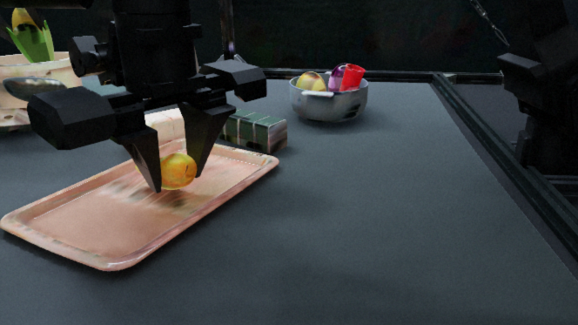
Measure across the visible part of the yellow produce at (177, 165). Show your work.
Actual size: about 3.3 cm
Edge pixels: (177, 152), (179, 188)
Apparent size = sqrt((179 - 177)^2 + (188 - 152)^2) = 36 px
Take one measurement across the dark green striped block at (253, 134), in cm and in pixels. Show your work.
Actual size: about 4.5 cm
Edge pixels: (250, 147), (259, 113)
Apparent size = sqrt((259 - 250)^2 + (147 - 113)^2) = 35 px
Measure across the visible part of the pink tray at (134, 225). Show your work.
Actual size: about 22.4 cm
Edge pixels: (46, 250), (264, 154)
Apparent size = sqrt((264 - 46)^2 + (250 - 154)^2) = 238 px
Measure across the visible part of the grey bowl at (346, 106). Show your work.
Actual size: about 11.3 cm
Edge pixels: (290, 97), (367, 97)
Apparent size = 367 - 290 = 77 px
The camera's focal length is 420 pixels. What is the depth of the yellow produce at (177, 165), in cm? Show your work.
Depth = focal length * actual size / apparent size = 420 * 3.3 / 36 = 38.5 cm
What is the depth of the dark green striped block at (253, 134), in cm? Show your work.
Depth = focal length * actual size / apparent size = 420 * 4.5 / 35 = 54.0 cm
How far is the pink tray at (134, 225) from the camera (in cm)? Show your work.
Depth = focal length * actual size / apparent size = 420 * 22.4 / 238 = 39.5 cm
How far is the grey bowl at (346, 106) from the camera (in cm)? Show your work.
Depth = focal length * actual size / apparent size = 420 * 11.3 / 77 = 61.6 cm
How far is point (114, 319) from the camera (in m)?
0.27
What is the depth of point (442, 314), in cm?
27.5
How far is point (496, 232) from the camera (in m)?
0.36
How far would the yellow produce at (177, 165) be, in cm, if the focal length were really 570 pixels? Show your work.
Depth = focal length * actual size / apparent size = 570 * 3.3 / 36 = 52.2 cm
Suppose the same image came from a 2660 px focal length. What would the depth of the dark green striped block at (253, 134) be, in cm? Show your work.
Depth = focal length * actual size / apparent size = 2660 * 4.5 / 35 = 342.0 cm
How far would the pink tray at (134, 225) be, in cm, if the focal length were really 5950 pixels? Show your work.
Depth = focal length * actual size / apparent size = 5950 * 22.4 / 238 = 560.0 cm
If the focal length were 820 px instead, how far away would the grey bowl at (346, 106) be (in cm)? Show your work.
Depth = focal length * actual size / apparent size = 820 * 11.3 / 77 = 120.3 cm
